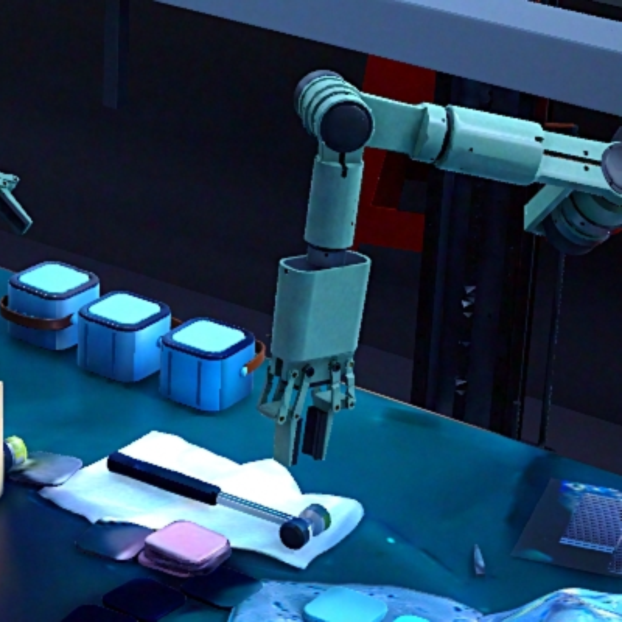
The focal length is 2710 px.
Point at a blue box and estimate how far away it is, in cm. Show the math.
Location: (204, 381)
Edge pixels: (160, 348), (253, 379)
Span in pixels = sqrt((253 - 160)**2 + (379 - 348)**2) = 98 px
Real span ~ 11.0 cm
Depth = focal length * real span / span in pixels = 2710 * 11.0 / 98 = 304.2 cm
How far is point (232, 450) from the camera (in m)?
2.87
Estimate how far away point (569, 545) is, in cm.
269.2
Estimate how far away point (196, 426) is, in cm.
291.6
